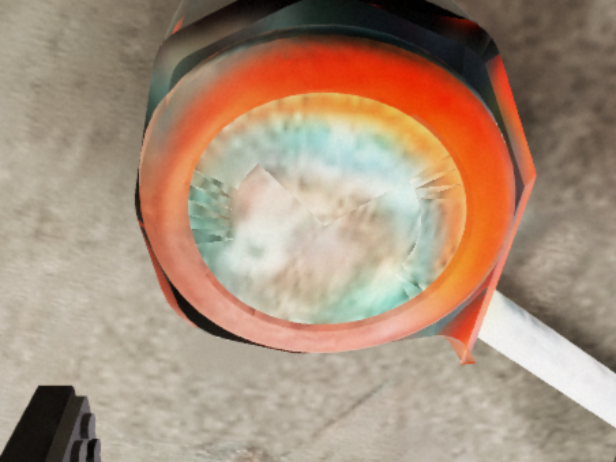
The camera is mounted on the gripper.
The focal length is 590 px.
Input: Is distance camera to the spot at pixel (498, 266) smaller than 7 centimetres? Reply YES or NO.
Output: NO
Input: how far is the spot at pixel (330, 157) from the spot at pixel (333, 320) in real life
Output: 2.9 centimetres
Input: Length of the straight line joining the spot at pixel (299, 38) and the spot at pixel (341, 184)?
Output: 2.0 centimetres
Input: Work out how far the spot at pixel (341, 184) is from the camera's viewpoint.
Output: 7.9 centimetres
